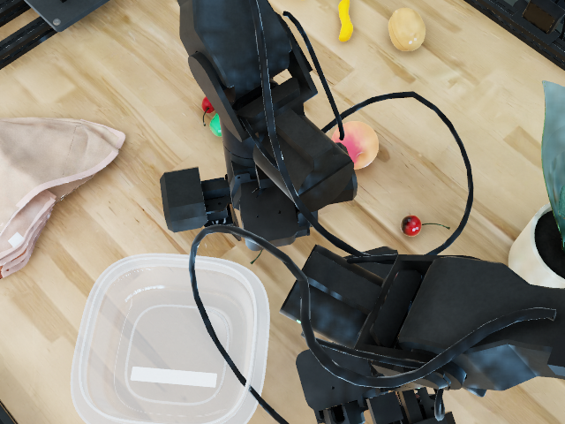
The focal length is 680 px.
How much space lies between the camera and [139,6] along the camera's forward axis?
2.908 ft

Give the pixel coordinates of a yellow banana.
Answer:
(344, 15)

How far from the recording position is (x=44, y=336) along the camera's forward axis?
27.11 inches

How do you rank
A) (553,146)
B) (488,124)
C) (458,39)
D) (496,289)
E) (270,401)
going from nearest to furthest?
1. (496,289)
2. (553,146)
3. (270,401)
4. (488,124)
5. (458,39)

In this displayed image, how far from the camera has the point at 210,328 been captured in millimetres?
633

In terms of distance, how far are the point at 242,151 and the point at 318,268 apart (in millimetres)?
167

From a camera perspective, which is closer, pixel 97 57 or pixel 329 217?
pixel 329 217

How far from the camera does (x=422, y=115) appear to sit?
0.81 meters

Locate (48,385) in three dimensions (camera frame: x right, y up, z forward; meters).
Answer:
(-0.230, -0.170, 0.667)

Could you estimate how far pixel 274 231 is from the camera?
1.955 feet

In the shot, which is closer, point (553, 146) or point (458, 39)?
point (553, 146)

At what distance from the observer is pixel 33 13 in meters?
0.88

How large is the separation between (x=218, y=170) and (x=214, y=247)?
97 millimetres

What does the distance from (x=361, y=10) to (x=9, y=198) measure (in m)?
0.49

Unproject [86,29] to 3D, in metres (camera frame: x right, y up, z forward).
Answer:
(-0.250, 0.233, 0.869)

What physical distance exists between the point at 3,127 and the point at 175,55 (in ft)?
0.73

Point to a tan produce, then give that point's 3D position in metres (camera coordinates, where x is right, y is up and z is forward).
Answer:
[413, 32], at (0.159, 0.218, 0.825)

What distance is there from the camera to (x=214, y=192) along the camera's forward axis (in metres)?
0.65

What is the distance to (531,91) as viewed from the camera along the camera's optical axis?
82.6 cm
